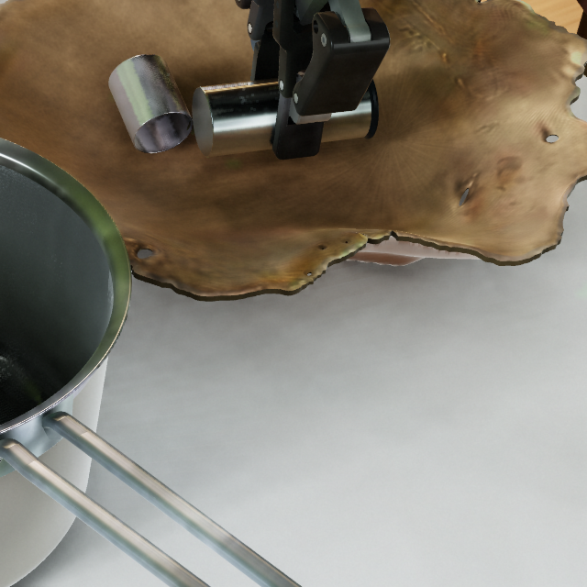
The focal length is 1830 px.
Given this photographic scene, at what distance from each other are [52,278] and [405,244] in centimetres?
16.7

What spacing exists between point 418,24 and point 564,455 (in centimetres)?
25.4

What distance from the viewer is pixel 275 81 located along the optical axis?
848 millimetres

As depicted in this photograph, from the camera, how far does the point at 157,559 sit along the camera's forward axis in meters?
0.55

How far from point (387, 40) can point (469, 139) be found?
12.4 cm

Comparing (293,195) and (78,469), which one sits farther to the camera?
(293,195)

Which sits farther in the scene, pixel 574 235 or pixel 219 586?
pixel 574 235

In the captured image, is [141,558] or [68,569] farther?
[68,569]

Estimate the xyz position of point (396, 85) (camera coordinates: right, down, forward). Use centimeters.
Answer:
(5.1, -10.2, 89.9)

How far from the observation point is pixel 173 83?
86.2 centimetres

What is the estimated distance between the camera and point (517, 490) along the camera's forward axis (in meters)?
0.75

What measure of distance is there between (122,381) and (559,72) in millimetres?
272

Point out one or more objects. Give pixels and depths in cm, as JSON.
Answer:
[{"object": "short metal cylinder", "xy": [152, 116], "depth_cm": 84.5}]

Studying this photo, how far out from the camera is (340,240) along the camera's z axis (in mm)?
777

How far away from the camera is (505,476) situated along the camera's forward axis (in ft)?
2.48

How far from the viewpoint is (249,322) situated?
0.80 meters

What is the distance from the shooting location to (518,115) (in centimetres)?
87.0

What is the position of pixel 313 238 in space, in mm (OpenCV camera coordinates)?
(8, -23, 784)
